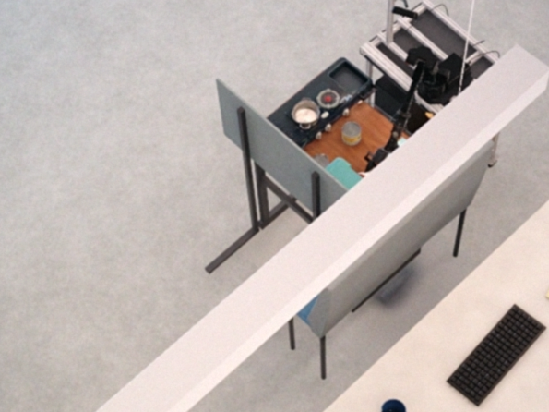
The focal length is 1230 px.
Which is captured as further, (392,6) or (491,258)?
(392,6)

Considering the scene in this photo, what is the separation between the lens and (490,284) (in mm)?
4121

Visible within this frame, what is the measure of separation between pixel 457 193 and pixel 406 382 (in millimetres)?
709

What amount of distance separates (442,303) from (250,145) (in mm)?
929

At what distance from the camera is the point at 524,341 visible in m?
3.995

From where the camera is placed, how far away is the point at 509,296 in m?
4.095

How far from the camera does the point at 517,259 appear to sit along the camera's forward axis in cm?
416.1

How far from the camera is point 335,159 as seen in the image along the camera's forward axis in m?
4.256

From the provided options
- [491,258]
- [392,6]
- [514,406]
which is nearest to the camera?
[514,406]

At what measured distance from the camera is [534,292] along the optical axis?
4.099m

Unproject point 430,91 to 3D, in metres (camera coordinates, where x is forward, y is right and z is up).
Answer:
(4.450, 0.561, 0.410)

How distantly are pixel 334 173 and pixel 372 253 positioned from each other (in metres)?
0.359

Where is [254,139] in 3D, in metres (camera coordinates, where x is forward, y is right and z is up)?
(4.413, -0.073, 0.240)

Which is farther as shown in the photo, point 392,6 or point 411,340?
point 392,6

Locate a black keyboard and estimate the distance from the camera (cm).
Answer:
[506,354], 397.6 cm

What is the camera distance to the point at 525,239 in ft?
13.764

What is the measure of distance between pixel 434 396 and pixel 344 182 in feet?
2.558

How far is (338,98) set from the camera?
14.688 feet

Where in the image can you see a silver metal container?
(303, 111)
